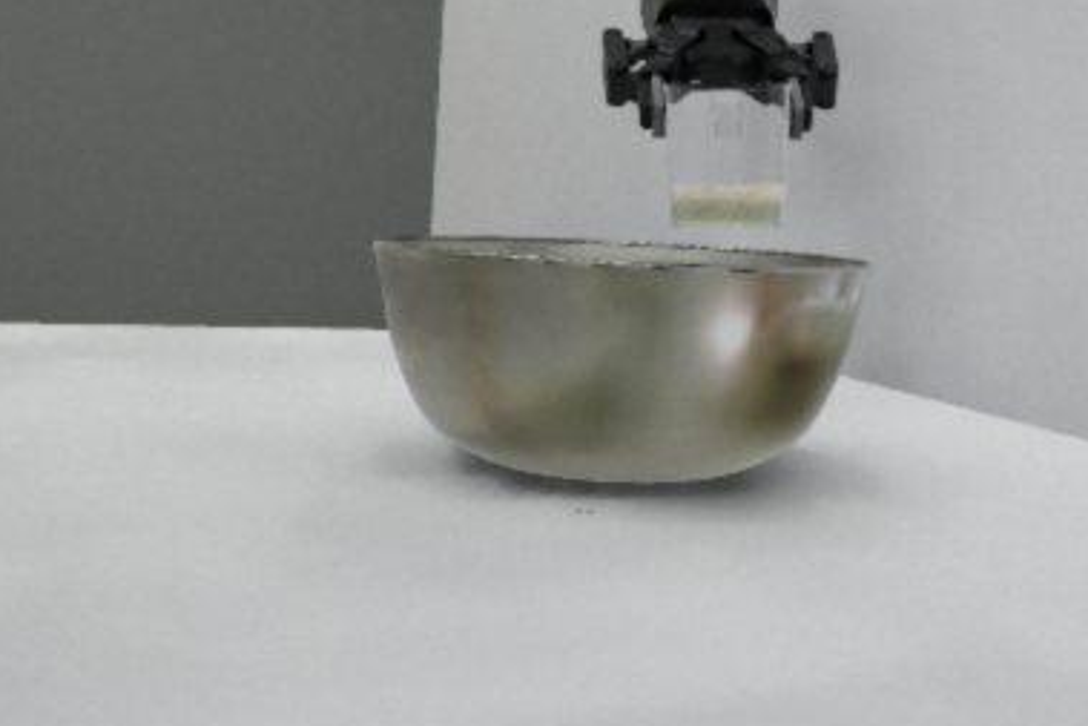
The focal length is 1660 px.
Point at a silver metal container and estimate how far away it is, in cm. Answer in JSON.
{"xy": [736, 354], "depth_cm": 62.7}
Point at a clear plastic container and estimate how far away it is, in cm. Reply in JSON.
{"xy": [750, 170], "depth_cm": 89.0}
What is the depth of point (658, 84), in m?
0.918
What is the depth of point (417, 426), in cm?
79.3
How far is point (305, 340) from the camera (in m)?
1.163
